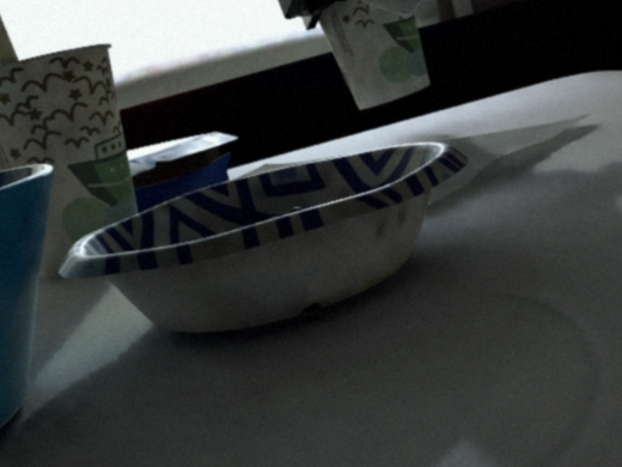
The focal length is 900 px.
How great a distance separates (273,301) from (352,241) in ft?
0.102

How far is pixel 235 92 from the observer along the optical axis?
137.2 centimetres

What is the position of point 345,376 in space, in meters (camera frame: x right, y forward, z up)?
(0.009, 0.233, -0.037)

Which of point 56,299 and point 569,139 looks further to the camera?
point 569,139

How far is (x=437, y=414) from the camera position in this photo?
196mm

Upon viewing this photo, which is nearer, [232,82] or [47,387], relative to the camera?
[47,387]

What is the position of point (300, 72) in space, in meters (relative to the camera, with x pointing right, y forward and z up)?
(-0.016, 1.379, 0.247)

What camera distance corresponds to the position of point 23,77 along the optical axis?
45.7 centimetres

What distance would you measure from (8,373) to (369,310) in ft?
0.356

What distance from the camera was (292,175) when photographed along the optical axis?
39.2cm

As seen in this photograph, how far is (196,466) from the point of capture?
0.202 meters

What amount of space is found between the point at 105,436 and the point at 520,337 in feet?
0.361

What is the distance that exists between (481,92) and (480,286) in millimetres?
1161

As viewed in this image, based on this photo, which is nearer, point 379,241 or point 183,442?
point 183,442

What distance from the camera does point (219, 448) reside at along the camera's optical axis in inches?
8.22

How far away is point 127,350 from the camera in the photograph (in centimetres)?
31.1

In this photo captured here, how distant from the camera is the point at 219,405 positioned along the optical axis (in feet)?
0.774
